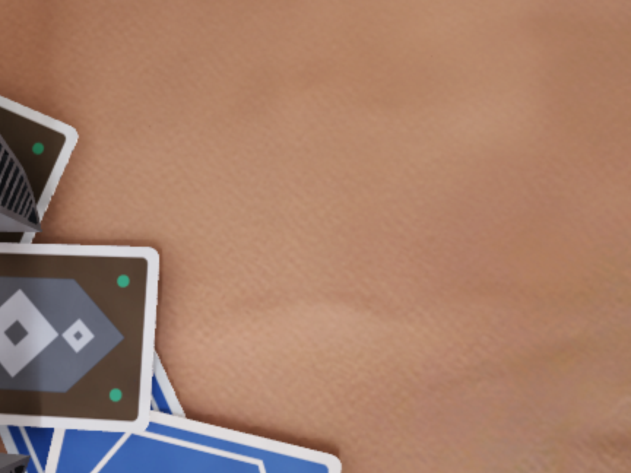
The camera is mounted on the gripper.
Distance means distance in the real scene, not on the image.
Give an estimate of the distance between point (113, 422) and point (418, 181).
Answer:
4.4 inches
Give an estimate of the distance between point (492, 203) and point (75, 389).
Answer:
5.2 inches
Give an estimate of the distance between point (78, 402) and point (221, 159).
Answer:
3.3 inches
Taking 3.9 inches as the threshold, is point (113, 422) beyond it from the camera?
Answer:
yes
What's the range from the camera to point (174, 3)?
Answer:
7.3 inches
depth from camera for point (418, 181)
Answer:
7.0 inches
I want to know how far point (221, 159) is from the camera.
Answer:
7.0 inches
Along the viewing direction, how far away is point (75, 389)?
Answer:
6.5 inches
